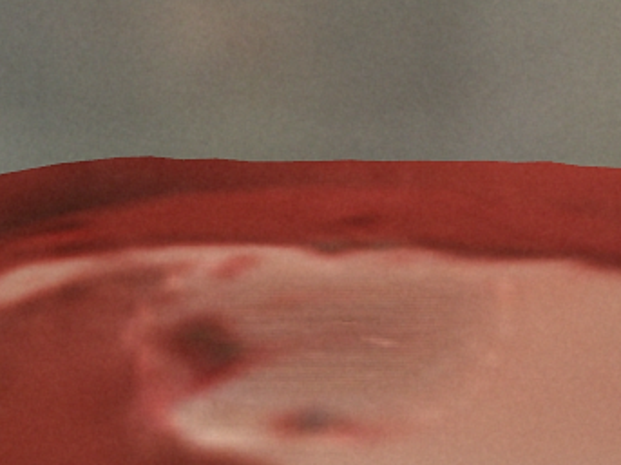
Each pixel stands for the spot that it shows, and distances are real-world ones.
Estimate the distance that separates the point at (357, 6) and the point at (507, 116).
3.1 centimeters
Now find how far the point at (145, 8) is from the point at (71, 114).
2.3 centimeters
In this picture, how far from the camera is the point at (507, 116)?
13.5 centimeters
